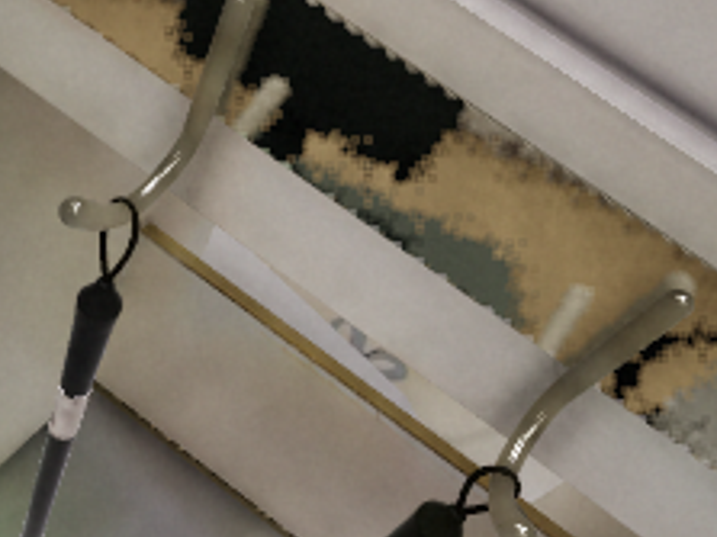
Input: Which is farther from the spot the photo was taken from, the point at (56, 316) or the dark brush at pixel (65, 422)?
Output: the point at (56, 316)
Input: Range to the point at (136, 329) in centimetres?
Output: 37.0 cm
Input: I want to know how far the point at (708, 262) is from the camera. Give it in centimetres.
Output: 9.9 cm
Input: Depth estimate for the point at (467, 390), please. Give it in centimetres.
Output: 12.6 cm
